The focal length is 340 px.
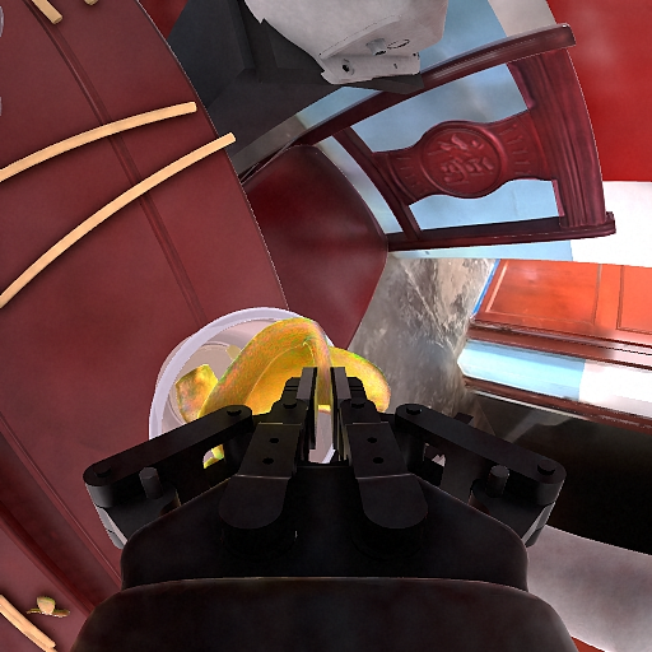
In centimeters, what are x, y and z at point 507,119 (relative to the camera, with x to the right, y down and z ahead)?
(29.6, -33.8, 42.3)

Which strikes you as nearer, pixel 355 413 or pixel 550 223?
pixel 355 413

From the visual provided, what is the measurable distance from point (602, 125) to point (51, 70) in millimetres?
966

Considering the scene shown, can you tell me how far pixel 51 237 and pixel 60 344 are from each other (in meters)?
0.064

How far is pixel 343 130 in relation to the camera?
56.8cm

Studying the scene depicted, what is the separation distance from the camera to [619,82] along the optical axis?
1.283 feet

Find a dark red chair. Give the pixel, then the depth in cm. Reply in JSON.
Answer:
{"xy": [290, 212], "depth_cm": 62.5}

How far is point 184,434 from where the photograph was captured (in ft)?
0.297

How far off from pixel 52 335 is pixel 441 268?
71.23 inches

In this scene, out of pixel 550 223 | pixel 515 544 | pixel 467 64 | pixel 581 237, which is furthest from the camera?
pixel 550 223

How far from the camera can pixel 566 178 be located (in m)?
0.446

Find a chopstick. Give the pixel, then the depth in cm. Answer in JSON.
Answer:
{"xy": [28, 273], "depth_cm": 13.6}

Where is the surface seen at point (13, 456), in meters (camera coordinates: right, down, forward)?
(-0.197, 0.082, 0.136)

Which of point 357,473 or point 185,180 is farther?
point 185,180

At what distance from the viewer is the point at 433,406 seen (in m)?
1.874

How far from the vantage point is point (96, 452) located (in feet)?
0.573

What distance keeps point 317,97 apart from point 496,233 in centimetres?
46.5

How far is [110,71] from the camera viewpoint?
5.67 inches

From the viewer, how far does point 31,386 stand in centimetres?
14.6
